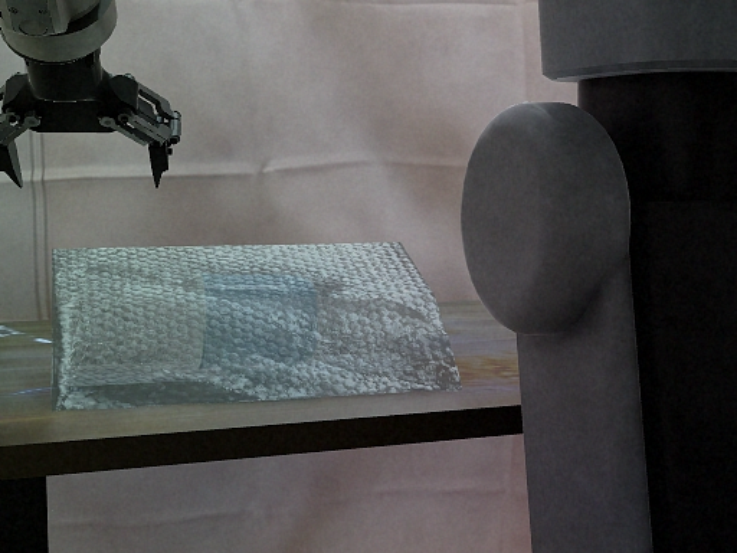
1. the depth at the spot at x=159, y=431?
A. 0.392 meters
B. 0.840 meters
B.
2. the depth at the silver-grey bubble wrap sheet at x=242, y=304?
A. 1.893 meters
B. 0.999 meters
C. 0.528 meters
B.
3. the depth at the spot at x=589, y=395?
A. 0.733 meters
B. 1.110 meters
A.
4. the depth at the spot at x=343, y=434?
A. 0.879 meters
B. 1.886 meters
A.
5. the depth at the spot at x=593, y=209?
A. 0.321 meters
B. 0.705 meters
C. 0.476 meters
D. 0.216 meters
B.
6. the depth at the spot at x=386, y=415?
A. 0.890 meters
B. 0.087 meters
C. 0.410 meters
D. 0.189 meters
A.
